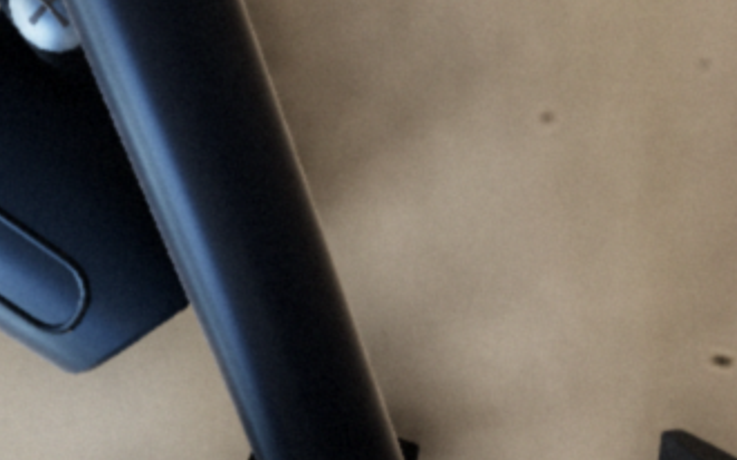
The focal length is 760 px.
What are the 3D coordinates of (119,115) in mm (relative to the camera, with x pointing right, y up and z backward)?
(-22, 10, -69)

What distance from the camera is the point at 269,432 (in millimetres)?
75

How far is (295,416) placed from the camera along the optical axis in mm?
73

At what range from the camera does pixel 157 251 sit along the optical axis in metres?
0.09

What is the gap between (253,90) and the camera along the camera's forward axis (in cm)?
6.9

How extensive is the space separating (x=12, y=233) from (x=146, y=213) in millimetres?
14

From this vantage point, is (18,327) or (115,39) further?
(18,327)

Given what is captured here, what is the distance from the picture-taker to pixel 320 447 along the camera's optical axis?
0.244 feet

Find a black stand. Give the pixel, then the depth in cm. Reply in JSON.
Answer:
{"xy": [110, 217], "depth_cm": 8.5}

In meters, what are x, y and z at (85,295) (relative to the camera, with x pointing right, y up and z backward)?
(-0.031, -0.007, -0.084)

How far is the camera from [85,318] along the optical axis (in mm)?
85

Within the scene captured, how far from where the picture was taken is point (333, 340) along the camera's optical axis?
0.07m

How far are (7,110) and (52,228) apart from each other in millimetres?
14

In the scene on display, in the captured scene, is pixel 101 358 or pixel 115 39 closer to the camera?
pixel 115 39

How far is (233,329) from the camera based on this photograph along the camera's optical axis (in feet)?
0.23

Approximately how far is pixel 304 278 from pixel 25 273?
34 millimetres
